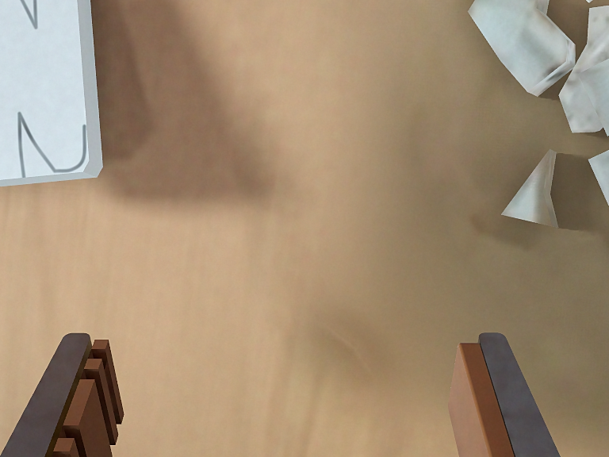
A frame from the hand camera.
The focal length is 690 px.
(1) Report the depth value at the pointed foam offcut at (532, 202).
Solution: Approx. 21.1 centimeters
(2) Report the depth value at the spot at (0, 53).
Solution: Approx. 19.8 centimeters
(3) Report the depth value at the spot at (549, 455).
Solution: Approx. 8.4 centimeters
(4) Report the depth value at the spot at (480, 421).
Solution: Approx. 8.9 centimeters
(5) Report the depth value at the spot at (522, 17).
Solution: Approx. 20.1 centimeters
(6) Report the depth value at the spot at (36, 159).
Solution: Approx. 19.5 centimeters
